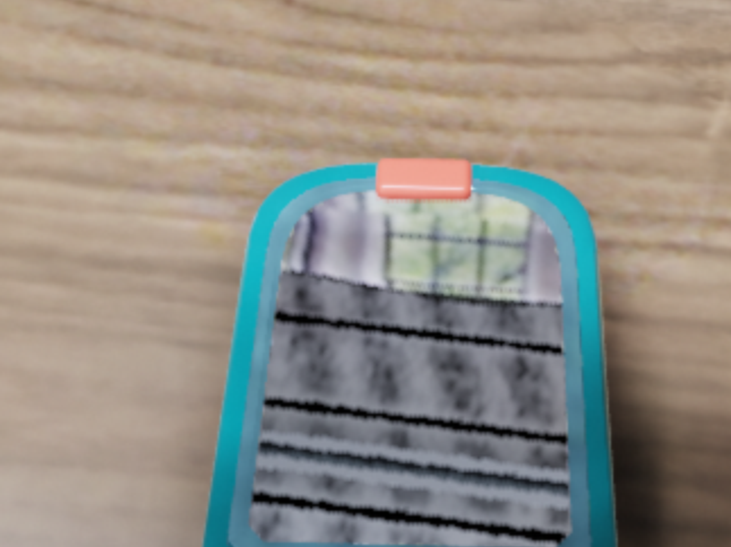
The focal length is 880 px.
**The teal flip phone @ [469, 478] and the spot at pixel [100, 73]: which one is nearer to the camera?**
teal flip phone @ [469, 478]

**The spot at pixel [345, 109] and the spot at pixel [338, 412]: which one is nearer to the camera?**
spot at pixel [338, 412]

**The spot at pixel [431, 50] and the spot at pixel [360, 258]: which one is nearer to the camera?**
spot at pixel [360, 258]

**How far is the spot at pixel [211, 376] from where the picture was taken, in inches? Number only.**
5.6

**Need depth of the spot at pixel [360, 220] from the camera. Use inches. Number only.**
5.0

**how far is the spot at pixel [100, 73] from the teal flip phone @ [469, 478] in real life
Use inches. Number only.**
4.4

